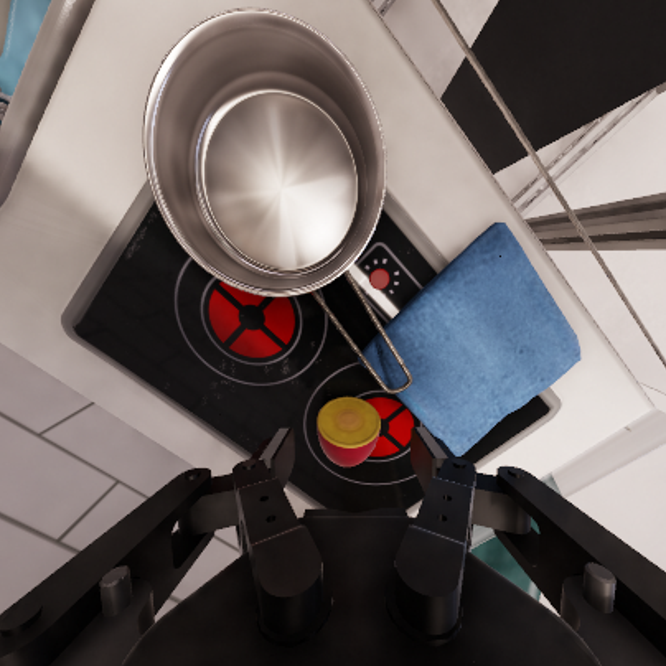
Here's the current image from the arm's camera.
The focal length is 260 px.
<question>I want to know how far the silver pot near (304, 119) is from pixel (506, 523). Answer in centimetres. Answer in a sentence.</question>
<answer>Pixel (506, 523) lies at a distance from the silver pot near (304, 119) of about 19.1 cm.</answer>
<question>Can you tell if the silver pot near (304, 119) is closer to the camera than the blue folded cloth near (464, 381)? Yes or no?</question>
<answer>Yes.</answer>
<question>Please estimate how far pixel (533, 51) lies from the blue folded cloth near (464, 381). Answer in centimetres. Answer in a sentence.</question>
<answer>A straight line from pixel (533, 51) to the blue folded cloth near (464, 381) would be 33.6 cm long.</answer>
<question>What distance is pixel (91, 398) from the camera at in centimetres? Tell me briefly.</question>
<answer>The camera's distance to pixel (91, 398) comes out to 19.6 cm.</answer>
<question>How far off is pixel (548, 180) from pixel (42, 68) in centimetres? Answer in a sentence.</question>
<answer>Measured in 3D, the distance from pixel (42, 68) to pixel (548, 180) is 23.0 cm.</answer>
<question>is the camera less than 6.4 cm away from pixel (317, 177)
Yes or no?</question>
<answer>No.</answer>
<question>Is pixel (506, 523) less than 4 cm from the camera? Yes or no?</question>
<answer>No.</answer>
